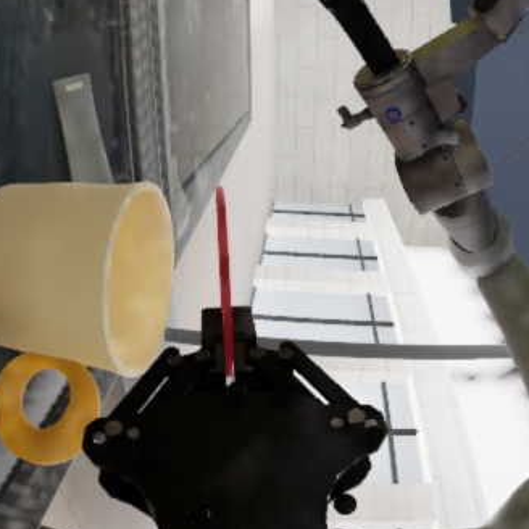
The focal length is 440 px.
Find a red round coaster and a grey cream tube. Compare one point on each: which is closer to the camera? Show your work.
Red round coaster: pixel (229, 362), depth ≈ 17.0 cm
Grey cream tube: pixel (83, 115), depth ≈ 27.9 cm
Compare the depths: 17.0 < 27.9
Answer: red round coaster
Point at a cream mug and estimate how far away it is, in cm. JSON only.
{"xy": [97, 289], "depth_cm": 16.0}
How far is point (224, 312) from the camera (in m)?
0.161
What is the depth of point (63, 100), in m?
0.260
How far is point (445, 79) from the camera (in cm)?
31.8
